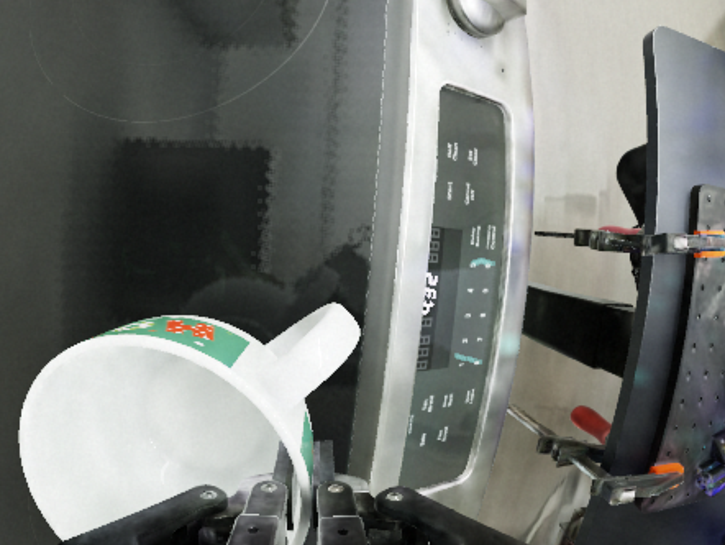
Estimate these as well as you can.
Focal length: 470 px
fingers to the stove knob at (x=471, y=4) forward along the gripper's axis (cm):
9.4
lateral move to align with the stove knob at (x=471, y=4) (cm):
10.6 right
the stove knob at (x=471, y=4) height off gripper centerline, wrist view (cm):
24.9 up
